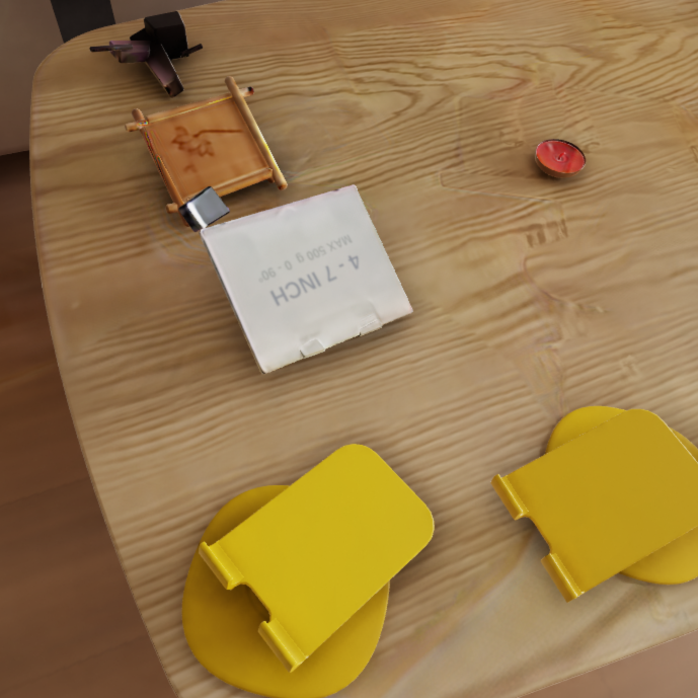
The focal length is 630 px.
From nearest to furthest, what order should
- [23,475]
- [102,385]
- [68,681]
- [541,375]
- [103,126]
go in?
[102,385]
[541,375]
[103,126]
[68,681]
[23,475]

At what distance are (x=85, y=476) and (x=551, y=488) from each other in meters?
0.610

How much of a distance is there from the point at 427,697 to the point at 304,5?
0.518 metres

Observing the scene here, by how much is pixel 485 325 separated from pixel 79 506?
1.833ft

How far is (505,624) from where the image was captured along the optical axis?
0.916 ft

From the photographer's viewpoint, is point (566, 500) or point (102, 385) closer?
point (566, 500)

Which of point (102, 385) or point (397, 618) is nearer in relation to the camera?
point (397, 618)

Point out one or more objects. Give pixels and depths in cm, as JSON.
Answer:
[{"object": "small bamboo stand", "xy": [176, 145], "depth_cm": 40.2}, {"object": "white printed box", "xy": [300, 298], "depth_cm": 32.4}, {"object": "black blocky gadget", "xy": [172, 40], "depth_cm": 46.5}, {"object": "yellow phone stand", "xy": [302, 624], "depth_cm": 24.8}]

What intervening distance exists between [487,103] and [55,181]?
313mm

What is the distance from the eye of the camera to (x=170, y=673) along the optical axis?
25.9 cm

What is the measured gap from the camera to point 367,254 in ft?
1.143

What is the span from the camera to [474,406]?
0.337m

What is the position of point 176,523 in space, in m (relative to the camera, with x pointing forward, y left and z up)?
(0.293, 0.079, -0.080)

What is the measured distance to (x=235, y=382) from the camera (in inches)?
13.18

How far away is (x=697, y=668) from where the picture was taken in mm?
678

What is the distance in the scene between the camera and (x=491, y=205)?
422 millimetres

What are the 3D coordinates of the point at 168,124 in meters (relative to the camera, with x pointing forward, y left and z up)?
(0.406, 0.115, 0.144)

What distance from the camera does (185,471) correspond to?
0.306m
